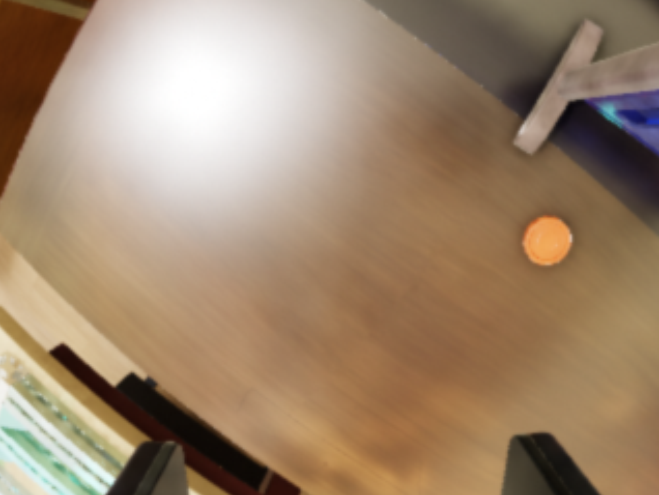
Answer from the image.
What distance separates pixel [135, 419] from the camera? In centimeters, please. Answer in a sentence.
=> From where the picture was taken, pixel [135, 419] is about 54.3 cm away.
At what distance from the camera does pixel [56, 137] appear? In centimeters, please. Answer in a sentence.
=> The depth of pixel [56, 137] is 35.7 cm.
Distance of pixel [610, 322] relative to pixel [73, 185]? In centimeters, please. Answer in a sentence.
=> The segment joining pixel [73, 185] and pixel [610, 322] has a length of 40.6 cm.
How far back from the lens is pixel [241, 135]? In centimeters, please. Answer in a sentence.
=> In this image, the depth of pixel [241, 135] is roughly 32.7 cm.
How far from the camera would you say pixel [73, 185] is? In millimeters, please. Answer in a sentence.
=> From the lens, pixel [73, 185] is about 365 mm away.
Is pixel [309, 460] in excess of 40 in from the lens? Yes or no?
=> no
